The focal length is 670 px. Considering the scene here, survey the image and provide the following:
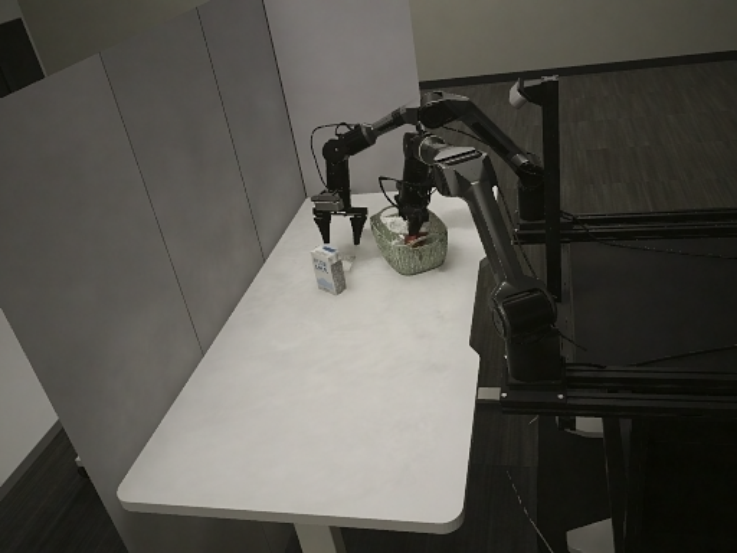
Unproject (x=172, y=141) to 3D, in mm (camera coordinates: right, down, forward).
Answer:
(-401, -275, 1357)

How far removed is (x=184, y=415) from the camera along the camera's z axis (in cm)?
129.5

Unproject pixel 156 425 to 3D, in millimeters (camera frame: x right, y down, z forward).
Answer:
(-407, 286, 1275)

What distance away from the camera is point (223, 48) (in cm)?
159.3

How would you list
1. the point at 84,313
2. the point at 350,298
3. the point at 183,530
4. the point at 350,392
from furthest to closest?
the point at 350,298, the point at 183,530, the point at 350,392, the point at 84,313

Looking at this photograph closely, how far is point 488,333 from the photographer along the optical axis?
8.507 ft

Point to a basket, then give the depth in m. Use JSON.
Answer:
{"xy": [431, 257], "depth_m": 1.584}

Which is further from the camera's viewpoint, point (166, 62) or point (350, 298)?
point (350, 298)

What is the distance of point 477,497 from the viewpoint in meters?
1.93

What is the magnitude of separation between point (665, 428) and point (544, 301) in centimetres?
48.8

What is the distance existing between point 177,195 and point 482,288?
5.753ft

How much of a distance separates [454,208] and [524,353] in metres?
0.84

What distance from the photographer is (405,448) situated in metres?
1.13

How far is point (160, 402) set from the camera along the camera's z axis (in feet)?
4.24

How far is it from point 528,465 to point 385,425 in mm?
986

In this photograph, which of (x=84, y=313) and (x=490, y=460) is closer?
(x=84, y=313)

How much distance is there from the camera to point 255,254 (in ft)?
5.69

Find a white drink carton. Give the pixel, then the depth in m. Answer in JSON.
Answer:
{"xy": [330, 264], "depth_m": 1.541}

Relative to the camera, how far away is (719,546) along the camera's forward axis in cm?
141.7
